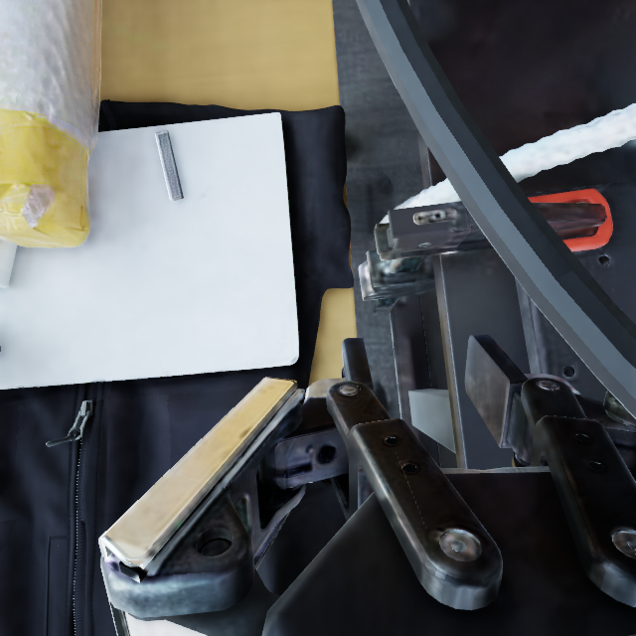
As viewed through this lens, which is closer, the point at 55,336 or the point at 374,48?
the point at 55,336

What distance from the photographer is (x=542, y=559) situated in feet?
0.245

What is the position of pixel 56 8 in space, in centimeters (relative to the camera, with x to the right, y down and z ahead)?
(-18.7, -22.1, 34.1)

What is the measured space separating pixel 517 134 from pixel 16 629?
44.9cm

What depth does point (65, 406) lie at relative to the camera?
0.365 meters

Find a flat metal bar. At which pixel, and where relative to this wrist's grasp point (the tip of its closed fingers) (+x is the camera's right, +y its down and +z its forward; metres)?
[176,195], offset (-0.144, -0.110, 0.198)

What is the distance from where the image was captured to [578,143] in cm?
20.8

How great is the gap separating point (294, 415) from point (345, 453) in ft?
0.064

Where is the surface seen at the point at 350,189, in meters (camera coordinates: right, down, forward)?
(0.078, -0.312, 1.159)

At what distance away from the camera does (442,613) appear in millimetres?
67

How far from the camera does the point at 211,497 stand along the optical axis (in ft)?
0.284

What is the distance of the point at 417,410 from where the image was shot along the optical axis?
0.920m

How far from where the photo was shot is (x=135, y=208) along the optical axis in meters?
0.374

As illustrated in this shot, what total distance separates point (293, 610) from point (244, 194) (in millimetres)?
335

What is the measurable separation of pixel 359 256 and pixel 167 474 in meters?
1.069

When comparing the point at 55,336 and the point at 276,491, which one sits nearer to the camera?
the point at 276,491

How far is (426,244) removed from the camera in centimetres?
21.9
